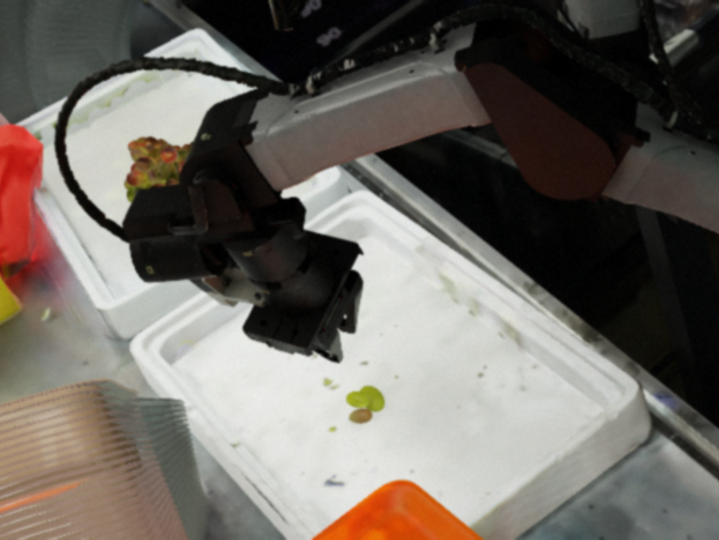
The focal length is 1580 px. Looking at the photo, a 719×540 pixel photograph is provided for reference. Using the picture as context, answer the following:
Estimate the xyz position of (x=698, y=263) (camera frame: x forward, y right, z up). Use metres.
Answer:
(1.560, 0.333, 0.006)

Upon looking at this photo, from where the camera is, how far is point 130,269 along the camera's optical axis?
175.3 centimetres

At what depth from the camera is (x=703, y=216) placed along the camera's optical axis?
3.533 feet

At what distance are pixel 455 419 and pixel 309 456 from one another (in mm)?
137

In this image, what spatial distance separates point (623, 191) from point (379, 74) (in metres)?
0.182

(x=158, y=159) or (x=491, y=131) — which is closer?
(x=158, y=159)

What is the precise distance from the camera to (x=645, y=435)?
1.327 m

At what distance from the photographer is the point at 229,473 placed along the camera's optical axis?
1.451 m

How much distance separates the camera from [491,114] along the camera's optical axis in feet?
3.372

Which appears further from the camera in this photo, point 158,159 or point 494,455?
point 158,159

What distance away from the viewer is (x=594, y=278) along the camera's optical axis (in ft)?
5.897

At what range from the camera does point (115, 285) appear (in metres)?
1.739

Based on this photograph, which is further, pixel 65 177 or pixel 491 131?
pixel 491 131

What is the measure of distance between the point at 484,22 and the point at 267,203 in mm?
204

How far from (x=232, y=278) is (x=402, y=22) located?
2.484ft

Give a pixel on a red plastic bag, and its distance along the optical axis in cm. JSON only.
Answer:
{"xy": [3, 223], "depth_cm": 179.6}

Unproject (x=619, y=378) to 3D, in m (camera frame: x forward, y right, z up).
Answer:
(1.324, 0.217, -0.091)

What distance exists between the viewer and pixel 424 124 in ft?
3.517
